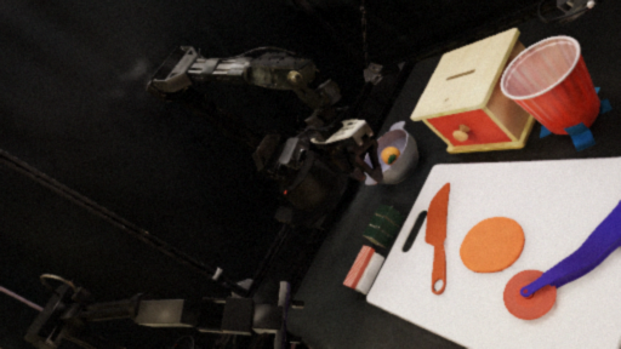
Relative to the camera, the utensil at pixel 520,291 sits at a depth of 467 millimeters.
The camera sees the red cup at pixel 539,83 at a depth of 581 millimeters.
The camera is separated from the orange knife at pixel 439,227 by 642 millimeters.
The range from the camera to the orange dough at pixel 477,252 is 552 millimeters.
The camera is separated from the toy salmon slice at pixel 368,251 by 709 millimeters.
